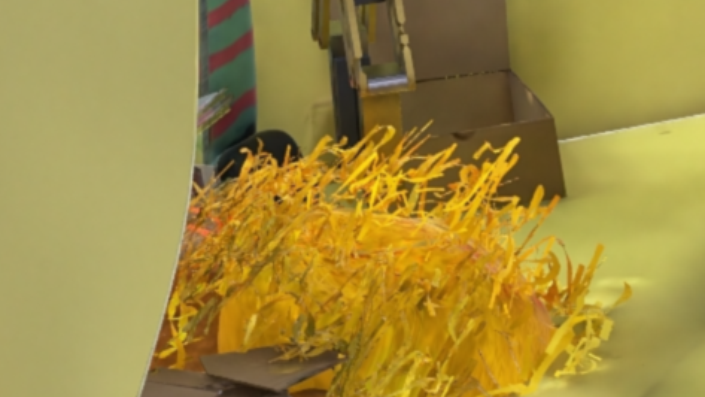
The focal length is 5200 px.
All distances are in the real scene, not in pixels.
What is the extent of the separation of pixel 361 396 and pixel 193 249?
0.609ft

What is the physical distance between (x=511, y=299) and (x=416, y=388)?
7.4 centimetres

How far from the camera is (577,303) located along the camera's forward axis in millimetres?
2783

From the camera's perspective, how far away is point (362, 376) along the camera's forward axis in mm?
2709

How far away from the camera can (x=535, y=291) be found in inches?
112.68

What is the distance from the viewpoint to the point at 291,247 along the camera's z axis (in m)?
2.698

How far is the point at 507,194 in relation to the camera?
3049 mm

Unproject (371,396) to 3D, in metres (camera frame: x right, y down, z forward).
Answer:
(0.010, 0.102, 2.687)

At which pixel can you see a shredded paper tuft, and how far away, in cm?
(401, 329), 271.6 cm

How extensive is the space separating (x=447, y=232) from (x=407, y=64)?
150 millimetres

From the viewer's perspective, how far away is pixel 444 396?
2.718 meters

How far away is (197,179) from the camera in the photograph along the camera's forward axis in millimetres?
3013

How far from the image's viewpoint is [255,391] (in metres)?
2.677

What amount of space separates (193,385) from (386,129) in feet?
0.940

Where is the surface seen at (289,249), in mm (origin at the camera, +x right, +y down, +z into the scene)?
(-32, 27, 2695)
